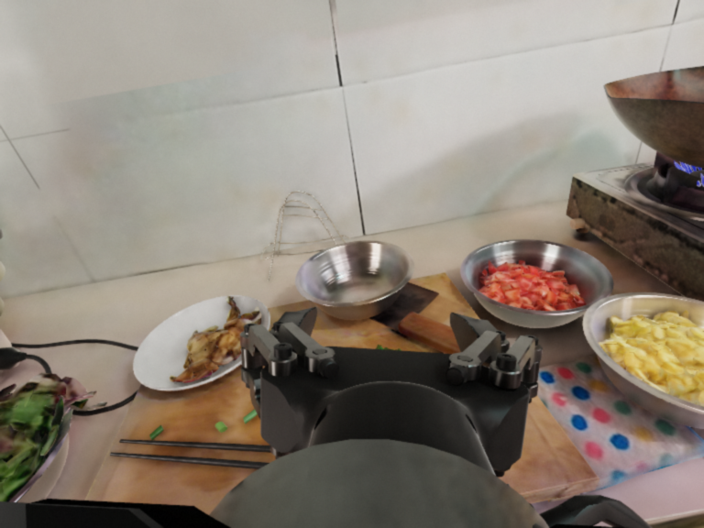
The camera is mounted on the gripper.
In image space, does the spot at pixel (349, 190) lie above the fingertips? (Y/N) Y
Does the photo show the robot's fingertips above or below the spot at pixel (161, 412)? above
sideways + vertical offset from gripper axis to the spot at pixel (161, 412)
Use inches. left by 9.6 / down by 6.3
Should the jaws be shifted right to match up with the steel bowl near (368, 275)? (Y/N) N
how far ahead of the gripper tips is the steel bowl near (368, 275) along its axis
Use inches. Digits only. 12.5
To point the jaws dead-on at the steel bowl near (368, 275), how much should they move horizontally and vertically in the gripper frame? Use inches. left by 0.6 / down by 1.6
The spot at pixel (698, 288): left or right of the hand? right
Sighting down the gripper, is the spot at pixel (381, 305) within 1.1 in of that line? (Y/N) N
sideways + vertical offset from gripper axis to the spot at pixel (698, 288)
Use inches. right by 14.8 / down by 1.0
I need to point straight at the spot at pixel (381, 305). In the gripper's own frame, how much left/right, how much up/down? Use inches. right by 0.2 / down by 2.2
